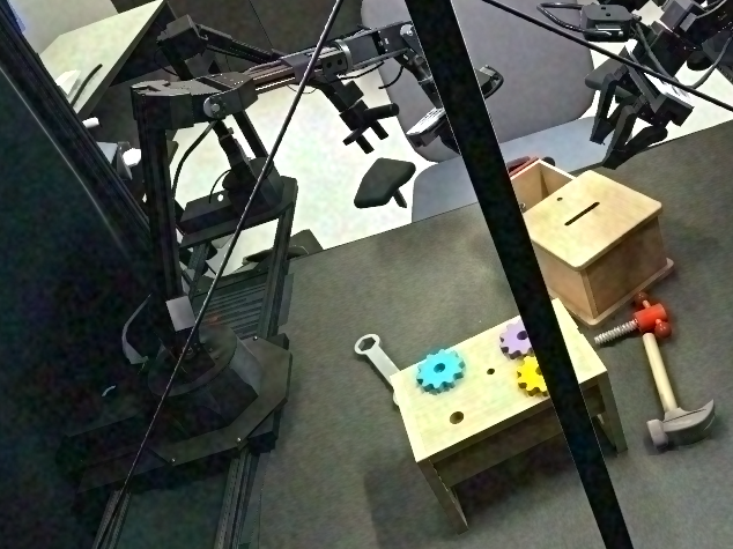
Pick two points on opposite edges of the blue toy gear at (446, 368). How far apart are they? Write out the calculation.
Physical size ~ 5.5 cm
Edge pixels: (417, 382), (464, 360)
Size in pixels = sqrt((464 - 417)**2 + (382 - 360)**2) = 52 px
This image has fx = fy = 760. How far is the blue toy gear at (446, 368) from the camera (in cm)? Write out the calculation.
Depth = focal length * physical size / size in pixels = 760 * 5.5 / 52 = 80.4 cm
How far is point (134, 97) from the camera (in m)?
0.89
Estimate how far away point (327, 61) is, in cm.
99.1
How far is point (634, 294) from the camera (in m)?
0.99
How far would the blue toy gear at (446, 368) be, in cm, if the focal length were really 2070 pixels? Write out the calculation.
Depth = focal length * physical size / size in pixels = 2070 * 5.5 / 52 = 218.9 cm
